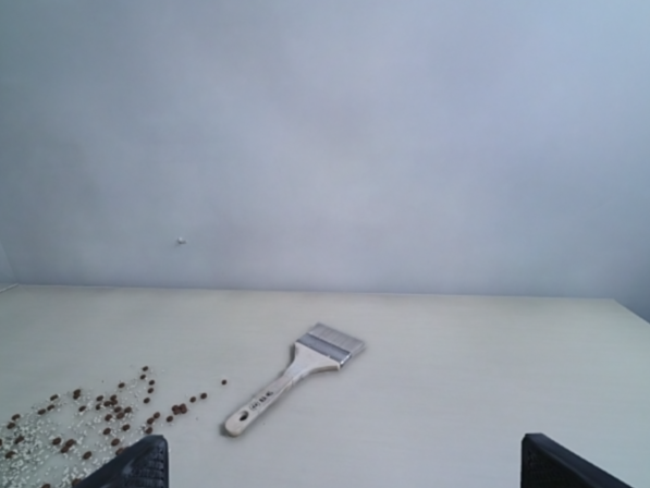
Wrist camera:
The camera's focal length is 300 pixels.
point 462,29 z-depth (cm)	48.2
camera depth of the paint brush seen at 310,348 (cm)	47.2
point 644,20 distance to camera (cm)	44.8
